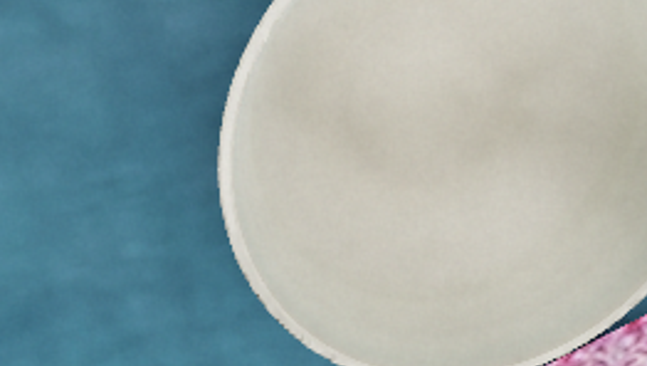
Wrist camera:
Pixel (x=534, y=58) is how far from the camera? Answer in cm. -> The z-distance from the camera to pixel (x=534, y=58) is 17.7 cm.
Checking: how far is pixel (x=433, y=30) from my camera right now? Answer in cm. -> The distance from the camera to pixel (x=433, y=30) comes out to 17.3 cm.
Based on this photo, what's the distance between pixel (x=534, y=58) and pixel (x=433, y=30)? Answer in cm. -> Pixel (x=433, y=30) lies at a distance from pixel (x=534, y=58) of about 3.0 cm.
